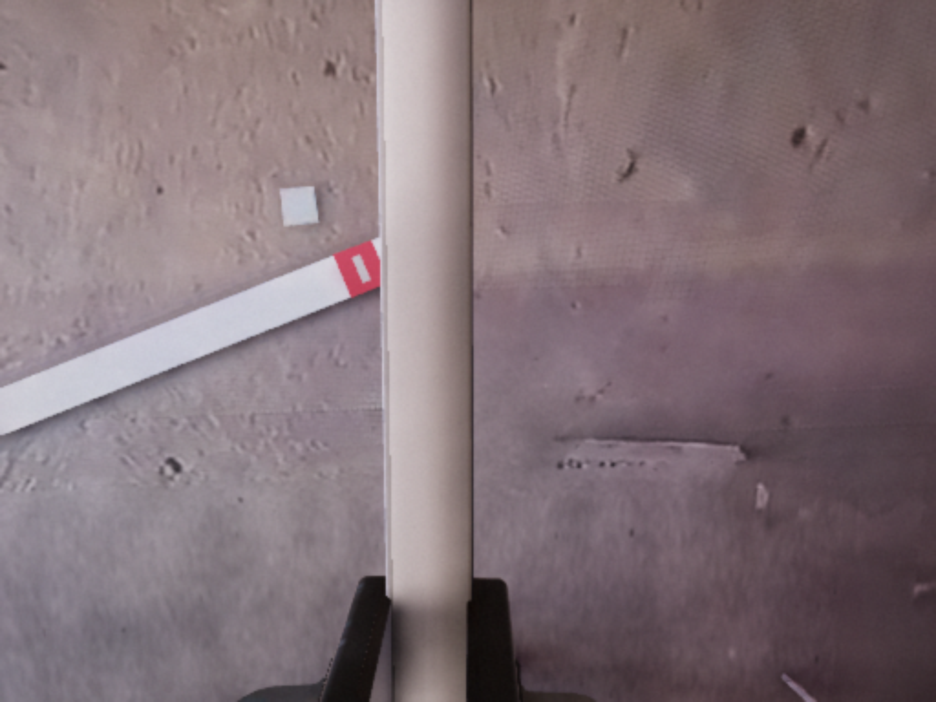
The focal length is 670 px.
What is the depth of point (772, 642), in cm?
105.5
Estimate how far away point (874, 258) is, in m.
0.975
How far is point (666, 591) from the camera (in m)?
1.034
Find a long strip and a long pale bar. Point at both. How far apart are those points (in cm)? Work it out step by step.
Long strip: pixel (265, 302), depth ≈ 92.8 cm
Long pale bar: pixel (421, 609), depth ≈ 10.6 cm
Difference across the image ≈ 29.4 cm
Depth difference = 92.8 - 10.6 = 82.2 cm
Total distance = sqrt(difference across the image^2 + depth difference^2) = sqrt(29.4^2 + 82.2^2) = 87.3 cm
